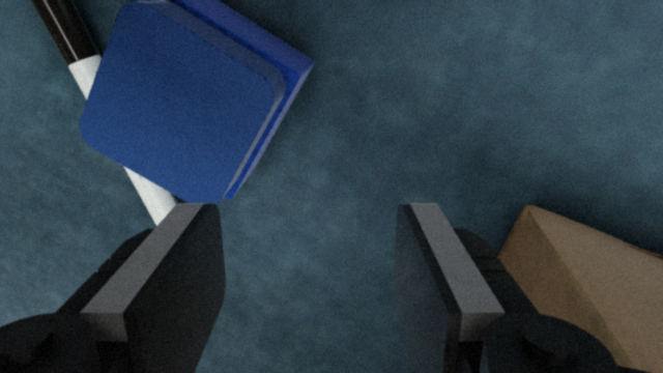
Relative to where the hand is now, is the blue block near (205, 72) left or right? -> left
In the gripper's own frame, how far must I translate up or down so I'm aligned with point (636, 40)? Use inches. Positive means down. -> -1.4
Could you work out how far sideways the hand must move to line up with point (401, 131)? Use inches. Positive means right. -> +1.5
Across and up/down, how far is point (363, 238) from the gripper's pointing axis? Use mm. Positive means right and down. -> [+22, +69]
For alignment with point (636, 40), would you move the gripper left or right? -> right
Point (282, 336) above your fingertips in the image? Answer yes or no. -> No
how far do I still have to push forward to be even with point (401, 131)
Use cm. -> 14.3
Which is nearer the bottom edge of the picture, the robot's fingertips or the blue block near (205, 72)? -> The robot's fingertips
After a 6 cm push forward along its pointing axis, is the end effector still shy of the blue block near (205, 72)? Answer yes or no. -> Yes
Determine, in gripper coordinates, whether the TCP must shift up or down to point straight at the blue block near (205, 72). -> up
